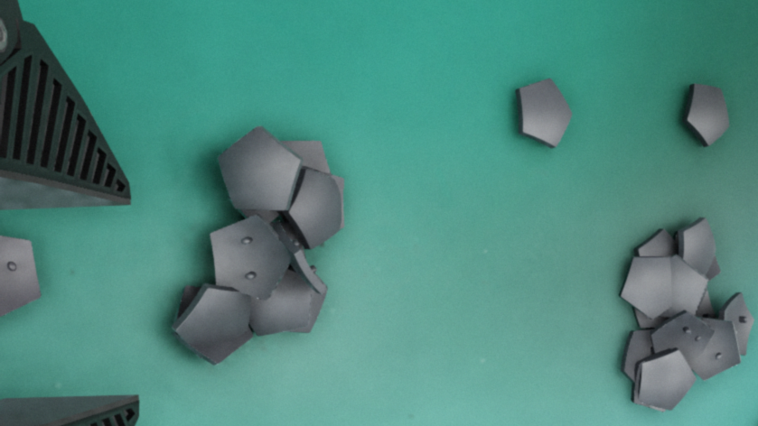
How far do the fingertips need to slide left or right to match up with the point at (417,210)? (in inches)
It comes to 2.4 inches to the right.
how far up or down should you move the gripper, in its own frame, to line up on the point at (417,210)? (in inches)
Target offset 0.9 inches up.
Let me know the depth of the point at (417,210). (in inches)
That's 10.9 inches.
